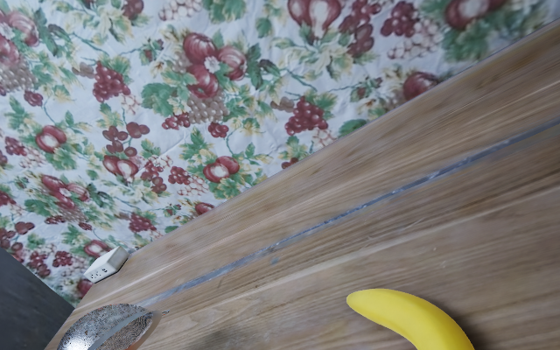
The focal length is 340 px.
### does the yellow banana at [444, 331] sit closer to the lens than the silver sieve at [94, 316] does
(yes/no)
Yes.

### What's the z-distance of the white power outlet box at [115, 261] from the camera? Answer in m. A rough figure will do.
Maybe 1.04 m.

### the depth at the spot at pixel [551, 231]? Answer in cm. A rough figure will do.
I'd estimate 30 cm.

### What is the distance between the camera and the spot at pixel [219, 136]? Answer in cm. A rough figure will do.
78 cm from the camera.

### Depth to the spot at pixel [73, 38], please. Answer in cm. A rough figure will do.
About 70 cm from the camera.

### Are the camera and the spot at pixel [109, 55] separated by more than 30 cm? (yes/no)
Yes.

